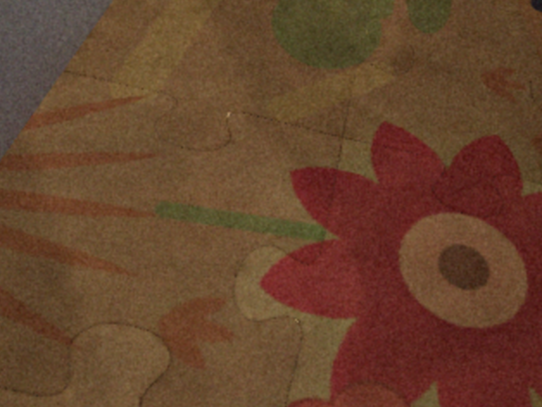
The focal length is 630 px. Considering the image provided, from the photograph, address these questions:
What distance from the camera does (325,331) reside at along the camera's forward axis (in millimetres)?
84

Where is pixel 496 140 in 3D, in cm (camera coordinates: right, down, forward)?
(4.1, -1.1, 10.9)

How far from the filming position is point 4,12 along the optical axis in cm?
12.2

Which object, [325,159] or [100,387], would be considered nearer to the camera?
[100,387]

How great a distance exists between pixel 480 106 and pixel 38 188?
0.251ft

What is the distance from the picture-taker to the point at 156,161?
100 mm

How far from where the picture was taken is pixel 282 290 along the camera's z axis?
8.8cm

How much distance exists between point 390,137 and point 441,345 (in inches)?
1.53

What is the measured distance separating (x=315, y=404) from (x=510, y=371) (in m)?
0.03

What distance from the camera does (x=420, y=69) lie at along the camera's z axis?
4.69 inches

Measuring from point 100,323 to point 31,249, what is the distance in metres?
0.01

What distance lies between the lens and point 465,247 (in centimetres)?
9.4

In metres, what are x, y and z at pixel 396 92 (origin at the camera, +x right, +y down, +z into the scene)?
(0.023, -0.021, 0.114)

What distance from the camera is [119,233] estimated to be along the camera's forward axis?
3.59 inches

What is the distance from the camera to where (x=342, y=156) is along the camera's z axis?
0.340 feet

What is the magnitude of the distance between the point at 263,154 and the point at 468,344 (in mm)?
43

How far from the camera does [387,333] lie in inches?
3.33

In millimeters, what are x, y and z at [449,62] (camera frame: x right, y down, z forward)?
(36, -28, 121)

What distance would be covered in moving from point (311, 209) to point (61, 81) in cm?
4.7
